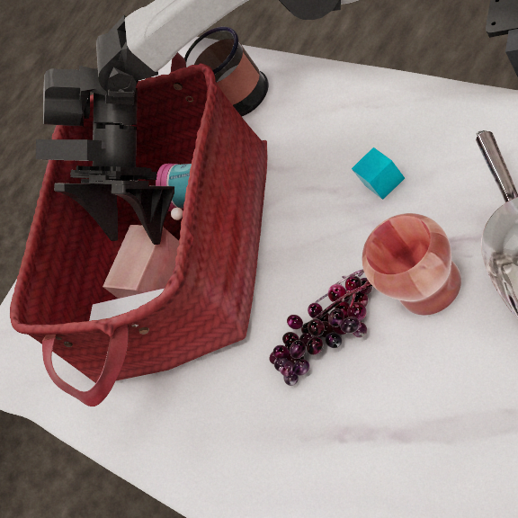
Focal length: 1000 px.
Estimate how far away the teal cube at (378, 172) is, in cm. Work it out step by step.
True size ≈ 5.5 cm
Edge pixels: (362, 157), (394, 188)
Size in pixels = √((394 - 362)² + (188 - 157)²) = 45 px
Depth = focal length · true size / size in pixels = 1000 · 5.5 / 45 = 122.2 cm
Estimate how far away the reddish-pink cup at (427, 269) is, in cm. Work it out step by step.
True size ≈ 11.9 cm
Edge pixels: (371, 233), (459, 290)
Size in pixels = √((459 - 371)² + (290 - 233)²) = 105 px
Depth = focal length · true size / size in pixels = 1000 · 11.9 / 105 = 113.3 cm
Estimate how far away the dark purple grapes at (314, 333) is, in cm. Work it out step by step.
True size ≈ 13.6 cm
Edge pixels: (273, 364), (367, 295)
Size in pixels = √((367 - 273)² + (364 - 295)²) = 117 px
Depth = focal length · true size / size in pixels = 1000 · 13.6 / 117 = 116.2 cm
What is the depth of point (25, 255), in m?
1.292
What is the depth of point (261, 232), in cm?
133.0
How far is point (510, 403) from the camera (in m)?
1.023
